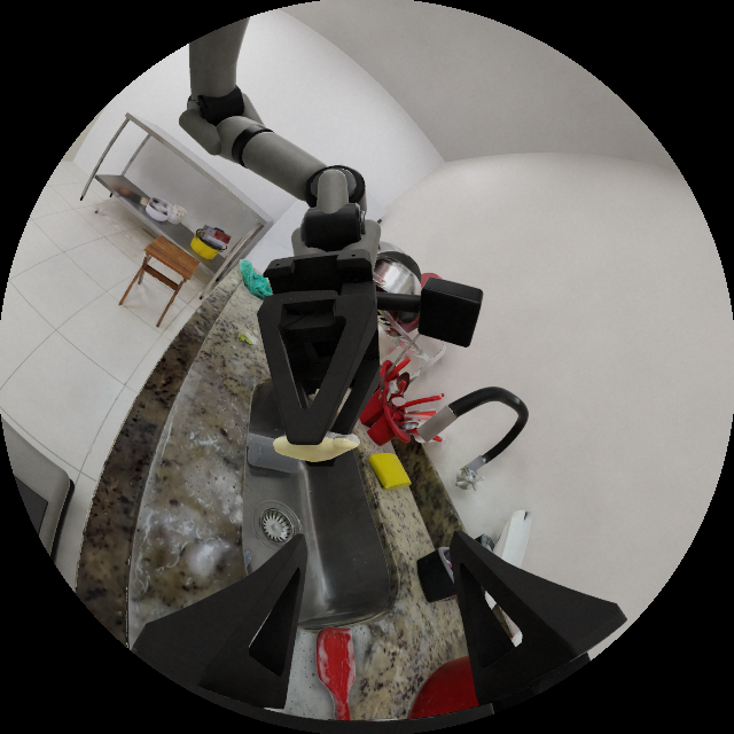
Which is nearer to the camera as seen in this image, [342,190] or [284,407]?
[284,407]

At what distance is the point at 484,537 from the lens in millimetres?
362

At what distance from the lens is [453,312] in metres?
0.16

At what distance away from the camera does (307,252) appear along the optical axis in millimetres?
201

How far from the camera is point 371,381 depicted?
160 millimetres

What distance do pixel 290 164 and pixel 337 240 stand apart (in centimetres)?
12.7

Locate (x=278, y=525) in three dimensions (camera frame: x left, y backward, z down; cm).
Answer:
(18.8, -44.3, 33.5)

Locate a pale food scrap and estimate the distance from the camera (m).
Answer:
(336, 444), 0.102 m

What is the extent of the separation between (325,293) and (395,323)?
51.7 cm

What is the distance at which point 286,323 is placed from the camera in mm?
130

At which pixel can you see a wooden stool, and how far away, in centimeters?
(161, 248), 109.6 centimeters

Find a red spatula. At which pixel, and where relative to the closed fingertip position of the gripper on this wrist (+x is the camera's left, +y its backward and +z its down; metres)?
[330,649], offset (0.042, -0.051, 0.212)

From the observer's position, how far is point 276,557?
6.5 cm

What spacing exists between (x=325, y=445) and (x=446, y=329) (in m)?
0.12

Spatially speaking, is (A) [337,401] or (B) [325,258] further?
(B) [325,258]

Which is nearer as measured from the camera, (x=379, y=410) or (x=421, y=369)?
(x=379, y=410)

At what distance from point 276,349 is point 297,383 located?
0.05 m

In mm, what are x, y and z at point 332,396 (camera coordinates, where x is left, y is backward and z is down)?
(15, -110, 13)

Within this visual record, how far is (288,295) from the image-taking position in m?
0.14

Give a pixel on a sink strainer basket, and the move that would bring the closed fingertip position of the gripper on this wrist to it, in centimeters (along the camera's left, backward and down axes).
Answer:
(272, 522), offset (20.3, -35.0, 25.0)

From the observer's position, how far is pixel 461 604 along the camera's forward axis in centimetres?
6.4
